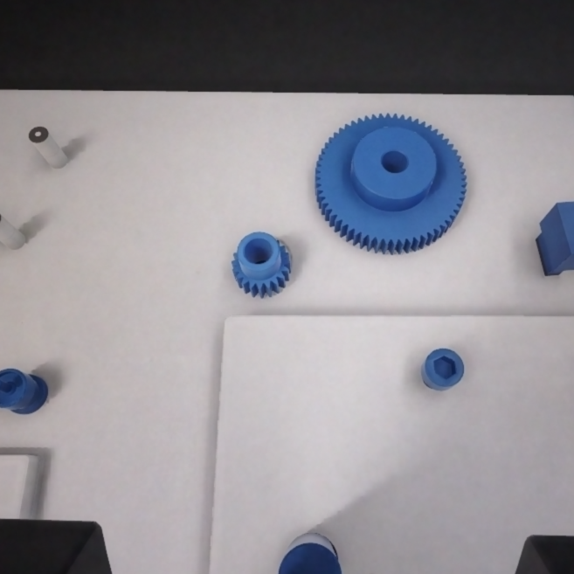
### Would the small blue gear at (x=262, y=275) make it through a 2 in-wide passage? Return a boolean.
true

### What's the 3D distance the small blue gear at (x=262, y=275) to the small blue stepped cylinder at (x=34, y=389) (inches)? Reply in plain English.
~3.5 in

### Tell me the distance from the viewpoint to the small blue gear at (x=262, y=275). Report lengths in inches. Reply in plain English.
Its depth is about 7.9 in.

